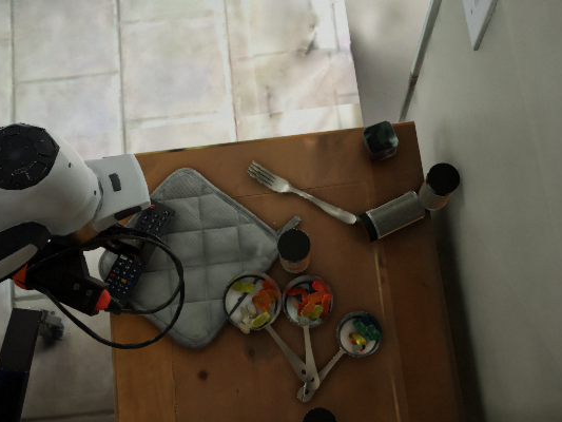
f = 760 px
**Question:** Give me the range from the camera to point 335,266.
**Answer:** Roughly 1.110 m.

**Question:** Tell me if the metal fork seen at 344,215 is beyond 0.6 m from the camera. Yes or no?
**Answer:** Yes.

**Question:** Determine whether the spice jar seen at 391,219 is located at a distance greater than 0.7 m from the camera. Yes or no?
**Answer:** Yes.

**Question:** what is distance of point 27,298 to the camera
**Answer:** Roughly 2.002 m.

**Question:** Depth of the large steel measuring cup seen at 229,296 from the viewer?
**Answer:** Roughly 1.091 m.

